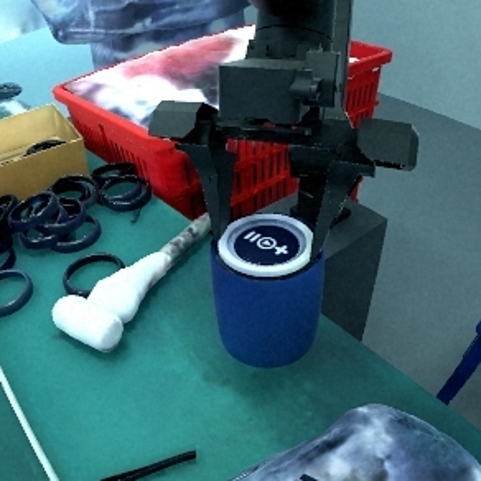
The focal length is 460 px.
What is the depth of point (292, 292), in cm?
30.9
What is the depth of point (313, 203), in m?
0.58
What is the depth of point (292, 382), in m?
0.42
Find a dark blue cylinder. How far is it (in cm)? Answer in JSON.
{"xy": [257, 330], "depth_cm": 33.1}
